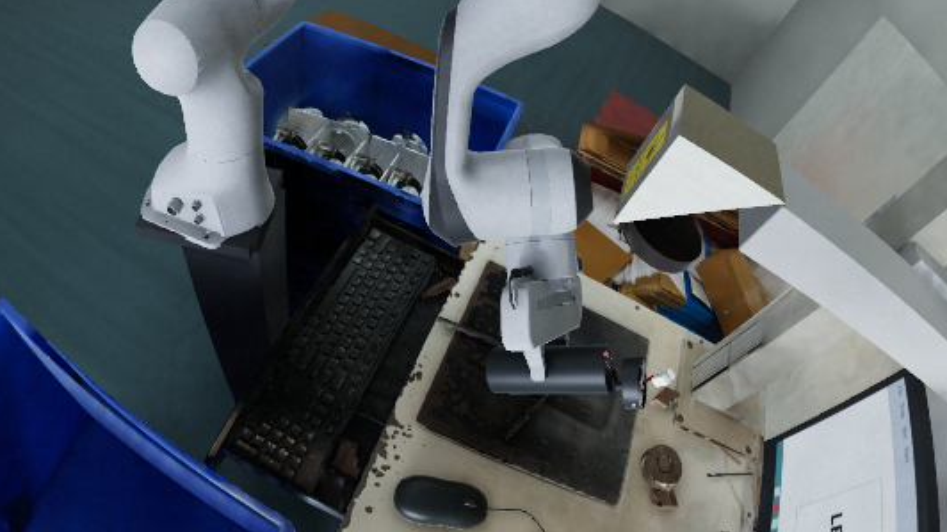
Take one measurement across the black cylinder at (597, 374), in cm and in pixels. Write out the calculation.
True span ≈ 23.3 cm
Edges: (486, 361), (669, 383)
Span in the image = √((669 - 486)² + (383 - 361)²) = 184 px
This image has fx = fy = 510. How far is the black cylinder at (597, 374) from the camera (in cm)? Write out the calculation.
Depth = focal length × true span / span in the image = 510 × 23.3 / 184 = 64.6 cm
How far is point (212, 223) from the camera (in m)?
0.638
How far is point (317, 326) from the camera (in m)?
0.739
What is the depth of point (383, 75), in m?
1.128
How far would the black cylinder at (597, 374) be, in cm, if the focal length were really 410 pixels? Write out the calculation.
Depth = focal length × true span / span in the image = 410 × 23.3 / 184 = 51.9 cm
